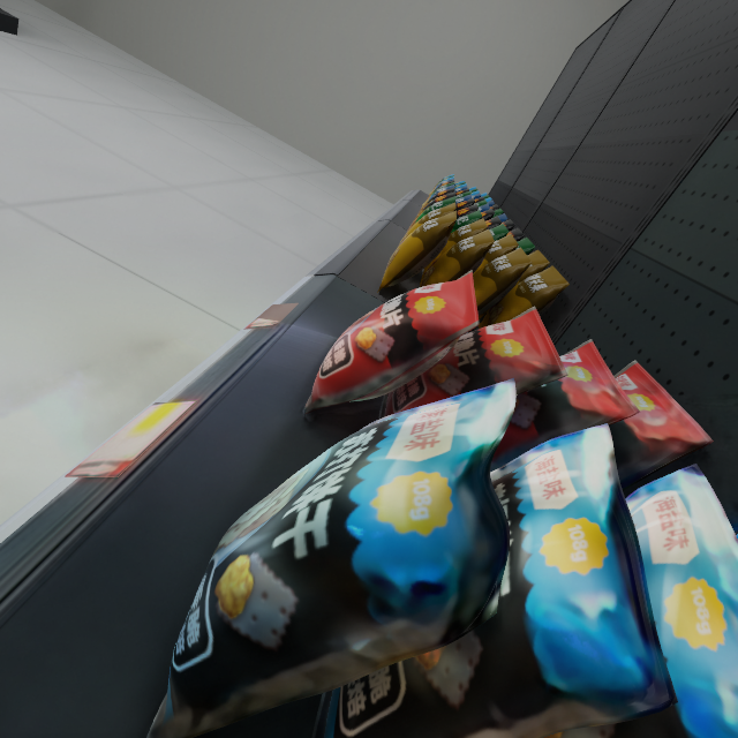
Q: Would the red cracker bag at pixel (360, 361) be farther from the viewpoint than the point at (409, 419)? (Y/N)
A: Y
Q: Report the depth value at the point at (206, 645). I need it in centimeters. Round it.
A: 17 cm
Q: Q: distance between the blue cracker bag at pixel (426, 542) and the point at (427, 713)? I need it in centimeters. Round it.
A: 9 cm
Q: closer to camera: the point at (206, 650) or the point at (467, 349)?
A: the point at (206, 650)
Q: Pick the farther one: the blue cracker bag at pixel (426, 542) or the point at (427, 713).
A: the point at (427, 713)
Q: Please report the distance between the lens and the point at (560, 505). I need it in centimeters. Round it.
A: 19 cm
